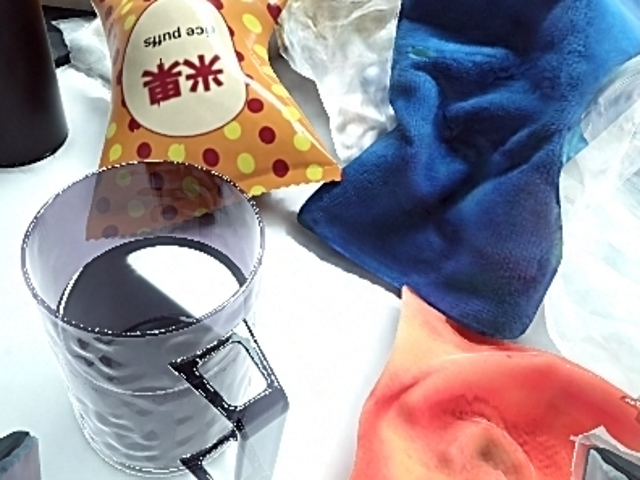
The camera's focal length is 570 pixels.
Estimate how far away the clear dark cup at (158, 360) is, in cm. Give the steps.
True span ~ 12.0 cm
Edge pixels: (130, 161), (174, 474)
Span in pixels = sqrt((174 - 130)**2 + (474 - 161)**2) = 316 px
Distance = focal length * true span / span in pixels = 570 * 12.0 / 316 = 21.6 cm
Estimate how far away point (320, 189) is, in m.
0.324
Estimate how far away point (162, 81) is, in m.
0.321
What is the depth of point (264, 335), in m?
0.277
